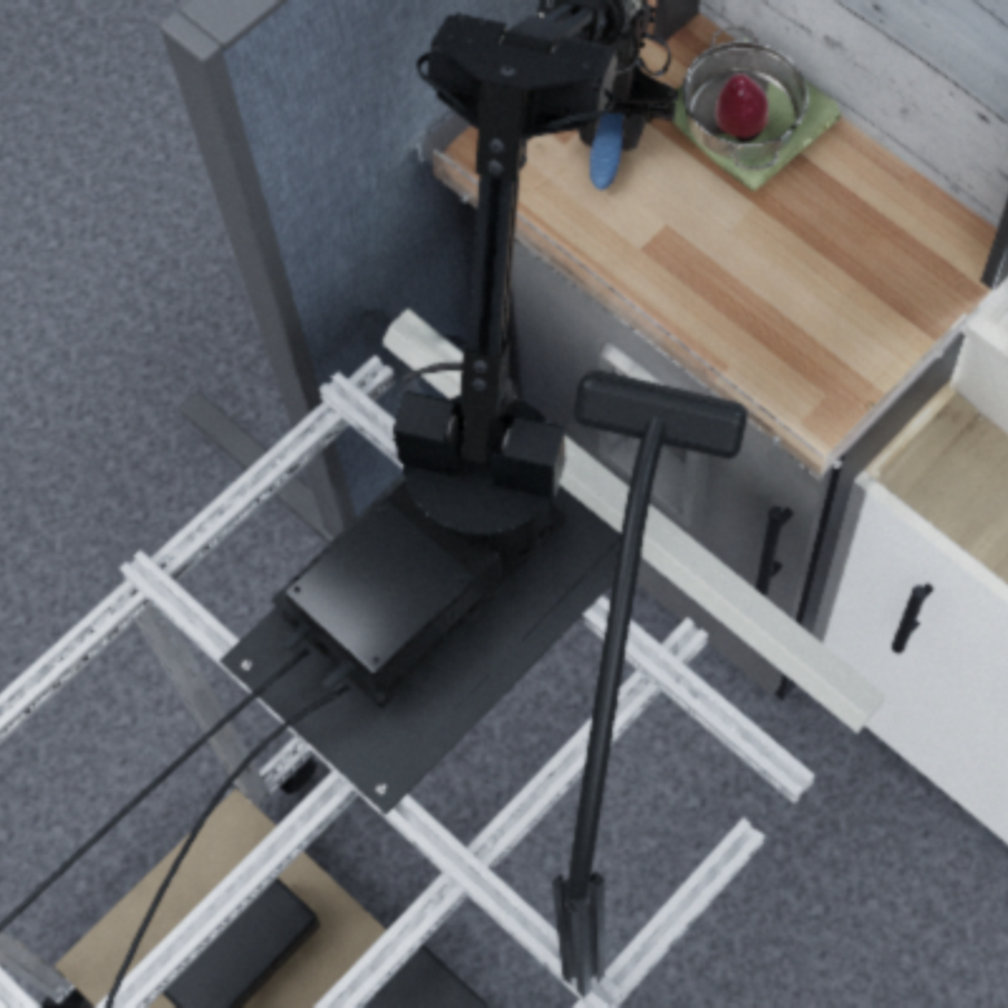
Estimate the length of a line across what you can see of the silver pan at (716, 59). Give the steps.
Physical span ≈ 10.0 cm
Opposite edges: (708, 148), (779, 50)
Span in the image = √((779 - 708)² + (148 - 50)²) = 121 px
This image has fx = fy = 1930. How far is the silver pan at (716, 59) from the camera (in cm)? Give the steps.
Depth = focal length × physical span / span in the image = 1930 × 10.0 / 121 = 159.5 cm
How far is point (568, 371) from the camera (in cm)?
168.8
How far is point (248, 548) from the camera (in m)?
2.016
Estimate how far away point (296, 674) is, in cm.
132.2
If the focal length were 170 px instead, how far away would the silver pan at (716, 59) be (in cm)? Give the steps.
Depth = focal length × physical span / span in the image = 170 × 10.0 / 121 = 14.0 cm
